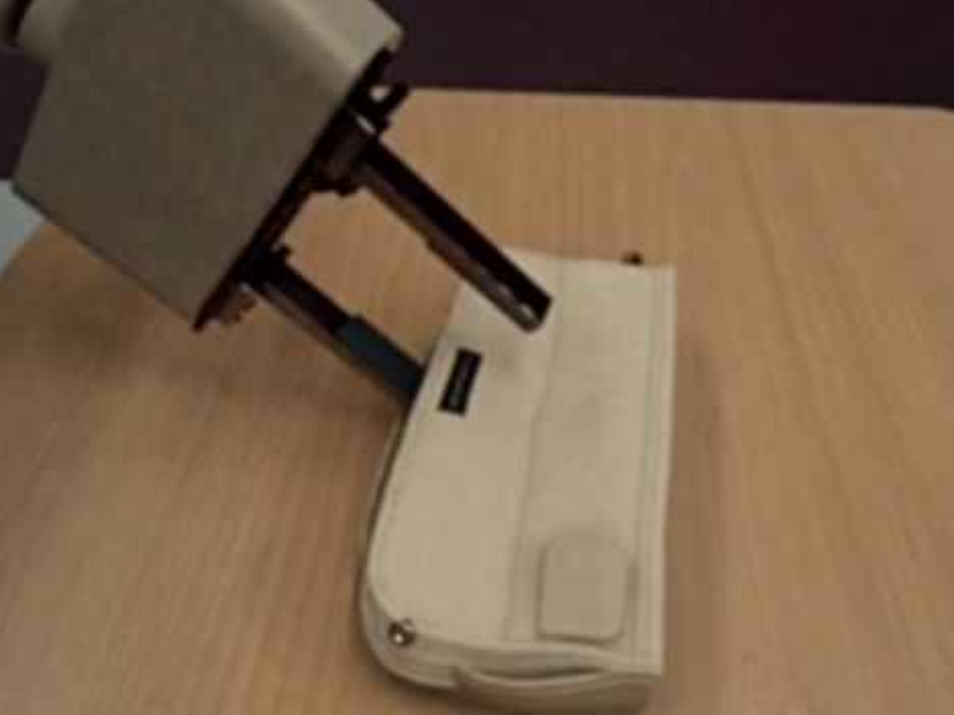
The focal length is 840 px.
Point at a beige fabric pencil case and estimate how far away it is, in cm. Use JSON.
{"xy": [461, 551], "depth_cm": 28.4}
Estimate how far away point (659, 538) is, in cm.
28.7
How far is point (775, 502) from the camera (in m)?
0.35
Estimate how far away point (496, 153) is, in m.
0.56
